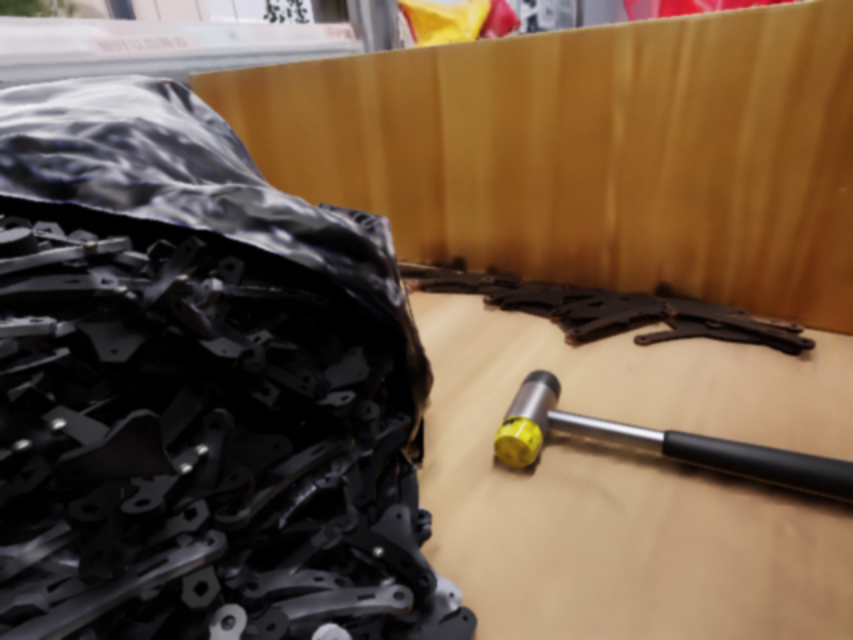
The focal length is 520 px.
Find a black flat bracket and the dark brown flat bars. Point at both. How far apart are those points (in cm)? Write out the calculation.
Black flat bracket: at (395, 583), depth ≈ 18.2 cm
Dark brown flat bars: at (769, 335), depth ≈ 34.3 cm
Difference in the image plane ≈ 25.3 cm
Depth difference = 34.3 - 18.2 = 16.1 cm
Straight-line distance = √(difference in the image plane² + depth difference²) = √(25.3² + 16.1²) = 30.0 cm
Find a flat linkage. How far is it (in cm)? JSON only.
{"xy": [19, 236], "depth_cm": 14.9}
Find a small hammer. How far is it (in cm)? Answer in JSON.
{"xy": [545, 387], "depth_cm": 28.8}
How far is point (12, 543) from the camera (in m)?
0.128
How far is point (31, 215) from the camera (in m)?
0.193
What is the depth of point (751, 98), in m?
0.331
